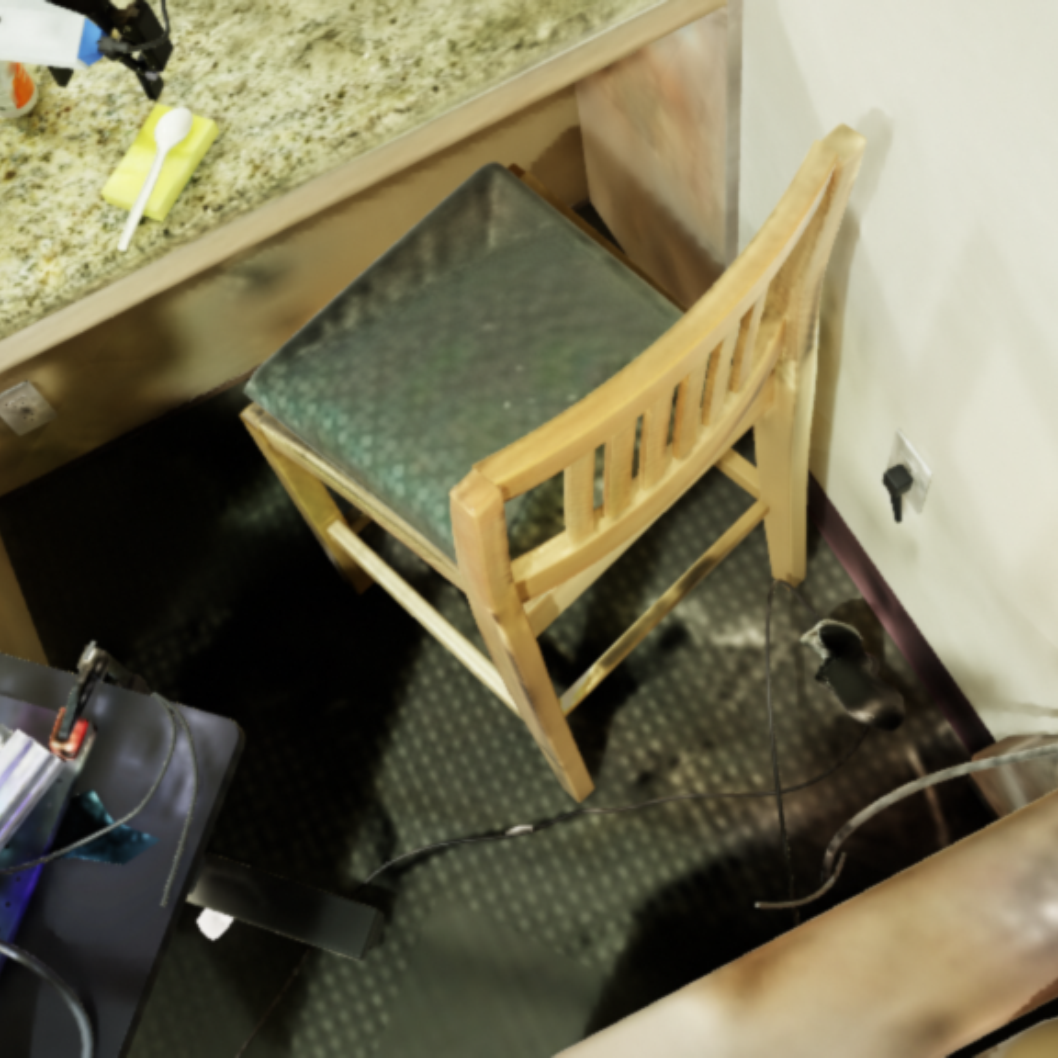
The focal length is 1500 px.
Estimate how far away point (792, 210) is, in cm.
124.6
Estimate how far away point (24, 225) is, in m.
1.486
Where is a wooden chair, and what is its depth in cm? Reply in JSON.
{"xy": [472, 397], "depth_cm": 168.1}
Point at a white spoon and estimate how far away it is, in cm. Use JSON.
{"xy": [175, 135], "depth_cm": 145.8}
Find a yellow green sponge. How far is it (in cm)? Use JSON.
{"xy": [171, 169], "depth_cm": 145.2}
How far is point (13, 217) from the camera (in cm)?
149.3
